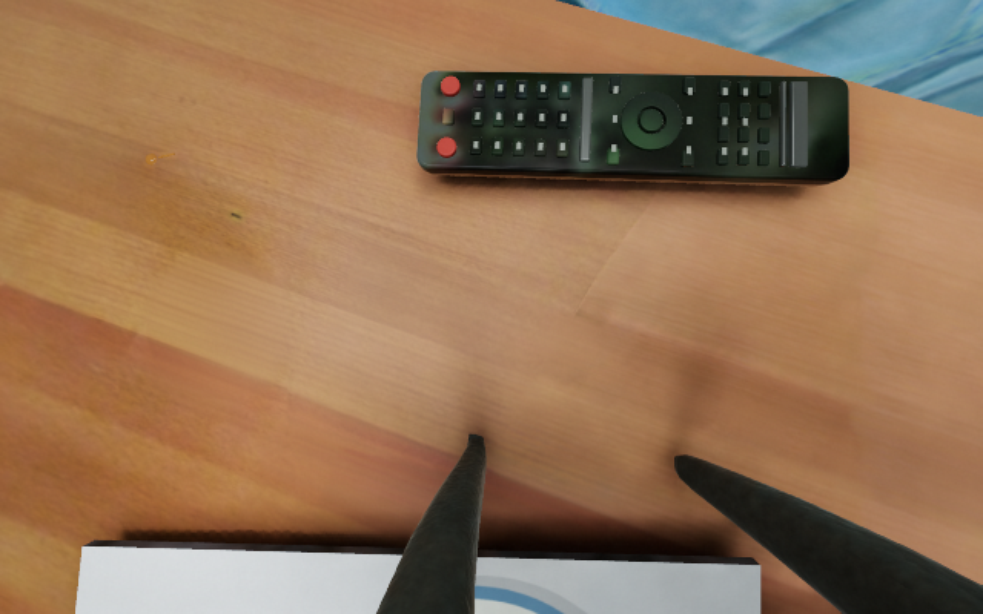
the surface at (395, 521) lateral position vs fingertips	8.1 cm left.
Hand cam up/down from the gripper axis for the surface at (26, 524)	Down.
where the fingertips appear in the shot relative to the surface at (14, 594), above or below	Above.
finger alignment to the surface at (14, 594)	26.3 cm left and 6.6 cm down.
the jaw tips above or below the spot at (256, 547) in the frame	Above.
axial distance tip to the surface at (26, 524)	0.7 cm.
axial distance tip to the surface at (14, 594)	0.7 cm.
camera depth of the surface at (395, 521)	13.4 cm.
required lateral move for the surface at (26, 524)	Left.
